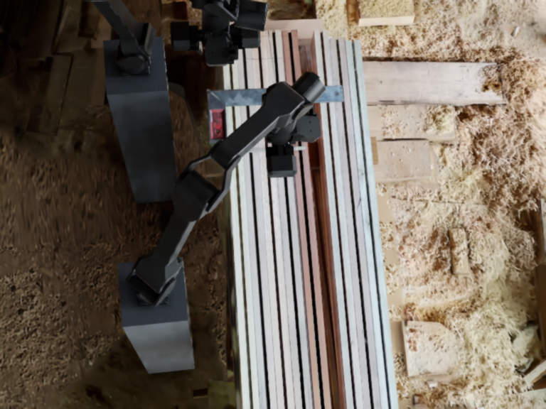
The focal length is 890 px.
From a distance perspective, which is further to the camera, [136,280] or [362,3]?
[362,3]

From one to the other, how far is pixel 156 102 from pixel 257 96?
0.248m

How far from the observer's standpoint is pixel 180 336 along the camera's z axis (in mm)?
2107

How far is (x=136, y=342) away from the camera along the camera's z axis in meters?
2.112

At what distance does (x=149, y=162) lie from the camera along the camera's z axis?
8.211 ft

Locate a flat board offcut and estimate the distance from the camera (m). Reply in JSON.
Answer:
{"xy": [419, 338], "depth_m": 2.142}

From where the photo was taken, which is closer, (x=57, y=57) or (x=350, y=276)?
(x=350, y=276)

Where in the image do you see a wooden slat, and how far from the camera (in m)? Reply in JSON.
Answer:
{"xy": [245, 349], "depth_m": 1.895}

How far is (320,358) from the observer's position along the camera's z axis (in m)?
1.900

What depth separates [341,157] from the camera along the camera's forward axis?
2.039m

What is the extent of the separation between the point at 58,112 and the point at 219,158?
4.642ft

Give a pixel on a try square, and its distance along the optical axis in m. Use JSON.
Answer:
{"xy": [216, 111], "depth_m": 2.048}

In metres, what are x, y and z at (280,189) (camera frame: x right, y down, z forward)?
(0.017, -0.033, 2.007)

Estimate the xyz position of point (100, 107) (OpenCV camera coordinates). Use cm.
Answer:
(-56.0, -31.5, 289.4)

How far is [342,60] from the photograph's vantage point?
2.114m

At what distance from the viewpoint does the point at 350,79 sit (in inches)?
82.70

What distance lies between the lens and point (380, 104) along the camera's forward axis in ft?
7.563

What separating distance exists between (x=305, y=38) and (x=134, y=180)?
735mm

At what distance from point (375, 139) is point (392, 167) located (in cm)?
12.4

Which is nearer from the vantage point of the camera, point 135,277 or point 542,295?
point 135,277
